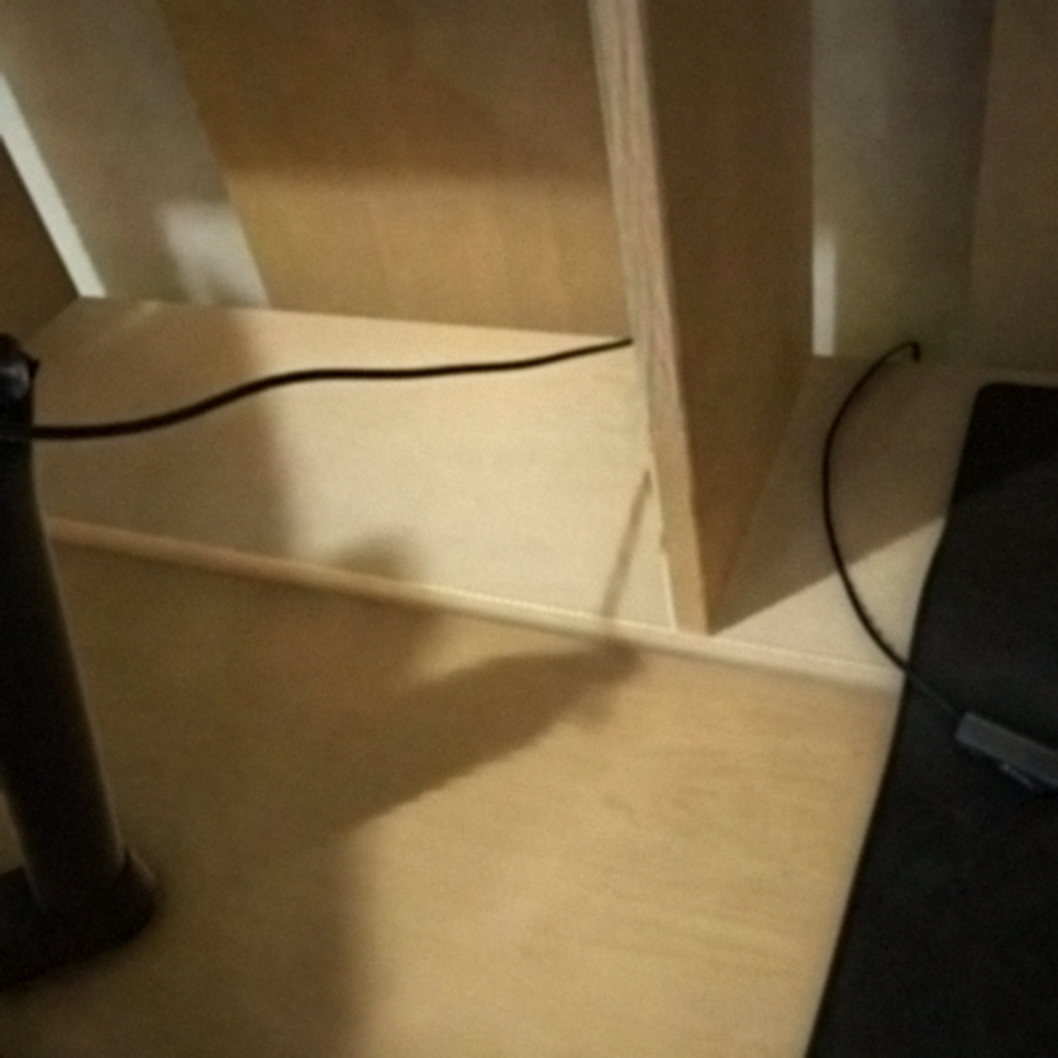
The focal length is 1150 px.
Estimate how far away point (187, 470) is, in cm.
73.9
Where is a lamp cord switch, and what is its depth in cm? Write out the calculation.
Location: (994, 741)
Edge pixels: (1002, 770), (1021, 732)
Span in pixels = sqrt((1021 - 1002)^2 + (770 - 732)^2) = 42 px
True span: about 1.8 cm
Depth = focal length * true span / span in pixels = 1150 * 1.8 / 42 = 49.3 cm
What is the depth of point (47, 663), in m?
0.413
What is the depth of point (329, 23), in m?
0.686
